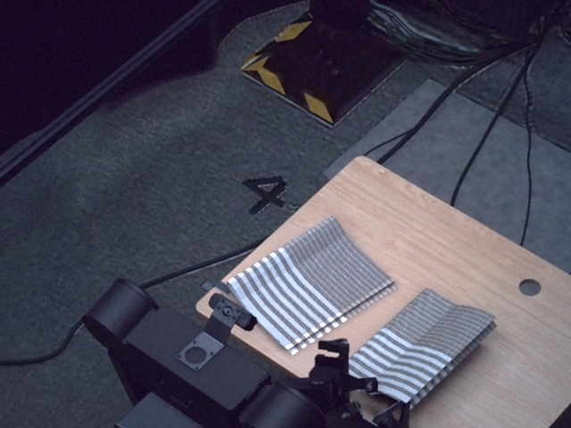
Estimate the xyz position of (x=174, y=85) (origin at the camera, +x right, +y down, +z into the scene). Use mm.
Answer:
(-322, -373, 5751)

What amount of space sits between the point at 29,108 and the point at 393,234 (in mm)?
1465

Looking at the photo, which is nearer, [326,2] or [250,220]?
[250,220]

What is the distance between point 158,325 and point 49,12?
1899mm

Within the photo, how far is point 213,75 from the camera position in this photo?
5.775 metres

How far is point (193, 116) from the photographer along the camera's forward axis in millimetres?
5667

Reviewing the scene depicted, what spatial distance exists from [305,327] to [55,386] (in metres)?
0.962

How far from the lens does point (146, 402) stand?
12.193 ft

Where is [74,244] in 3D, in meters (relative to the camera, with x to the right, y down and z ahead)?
(-0.569, 0.083, 5.355)

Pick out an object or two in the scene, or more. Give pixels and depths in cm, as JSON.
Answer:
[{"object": "striped placemat", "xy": [355, 311], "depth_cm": 438.1}]

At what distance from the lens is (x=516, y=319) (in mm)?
4363

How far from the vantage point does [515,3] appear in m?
5.659

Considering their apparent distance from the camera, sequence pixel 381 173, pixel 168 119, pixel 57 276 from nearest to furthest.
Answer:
pixel 381 173, pixel 57 276, pixel 168 119

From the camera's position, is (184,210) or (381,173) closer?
(381,173)

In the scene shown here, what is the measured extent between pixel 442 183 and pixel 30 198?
1.134 meters

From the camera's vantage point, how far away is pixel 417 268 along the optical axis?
4.463 metres

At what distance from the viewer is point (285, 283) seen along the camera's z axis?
4418mm

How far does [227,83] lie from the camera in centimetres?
575.3
